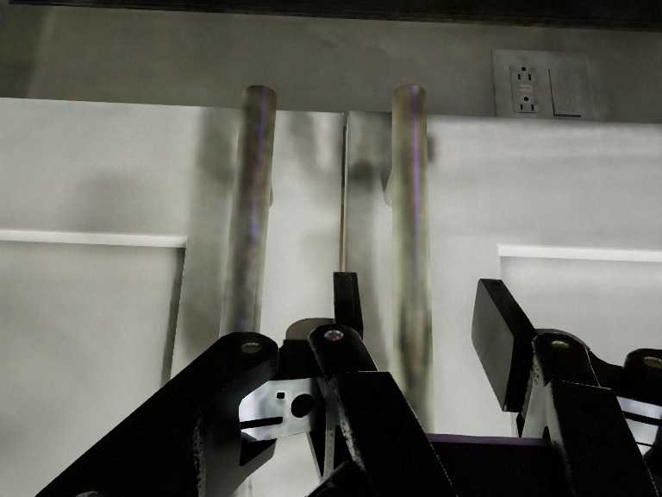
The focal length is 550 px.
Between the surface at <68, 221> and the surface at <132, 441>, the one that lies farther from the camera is the surface at <68, 221>.
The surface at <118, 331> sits 8.0 inches from the camera.
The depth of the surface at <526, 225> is 8.3 inches.
